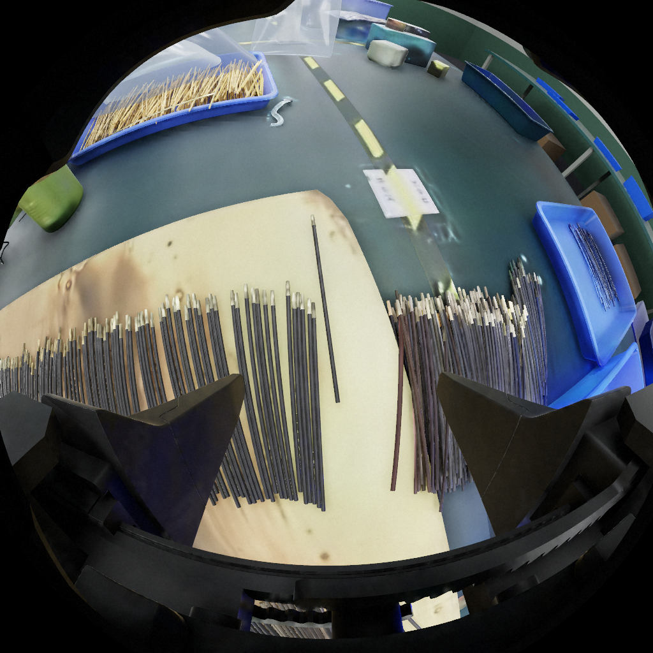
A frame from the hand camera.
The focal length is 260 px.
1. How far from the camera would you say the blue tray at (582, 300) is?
The camera is 200 mm from the blue tray at (582, 300).
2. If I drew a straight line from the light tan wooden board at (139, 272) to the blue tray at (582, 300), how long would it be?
Best guess: 441 mm.
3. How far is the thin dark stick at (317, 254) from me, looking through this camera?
172 mm, roughly.
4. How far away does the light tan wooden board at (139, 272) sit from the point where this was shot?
Its depth is about 155 mm.
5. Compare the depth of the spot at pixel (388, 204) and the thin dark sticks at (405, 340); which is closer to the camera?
The thin dark sticks at (405, 340) is nearer.
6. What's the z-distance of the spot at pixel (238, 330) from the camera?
Estimated at 153 mm.
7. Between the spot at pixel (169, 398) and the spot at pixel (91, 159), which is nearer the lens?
It's the spot at pixel (169, 398).
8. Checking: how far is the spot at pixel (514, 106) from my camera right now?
Depth: 315 mm.
